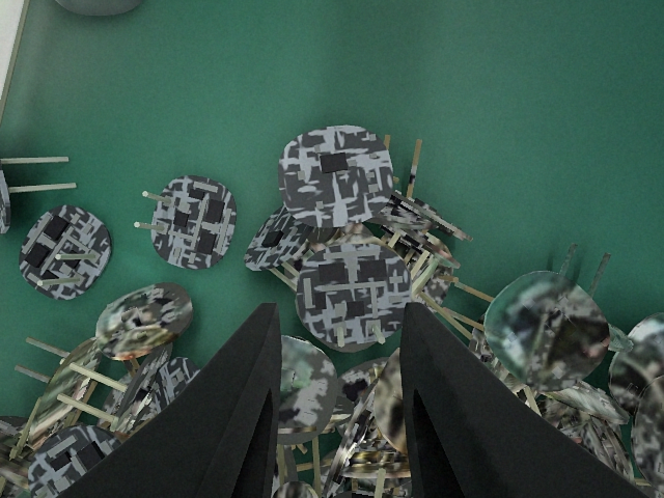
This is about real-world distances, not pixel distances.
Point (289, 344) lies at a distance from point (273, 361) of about 27 mm.
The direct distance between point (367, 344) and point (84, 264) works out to 81 mm.
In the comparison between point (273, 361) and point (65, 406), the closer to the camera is point (273, 361).
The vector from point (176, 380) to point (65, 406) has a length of 29 mm.
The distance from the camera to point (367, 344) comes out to 106 mm.
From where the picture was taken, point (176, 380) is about 109 mm away.
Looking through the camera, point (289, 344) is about 102 mm away.
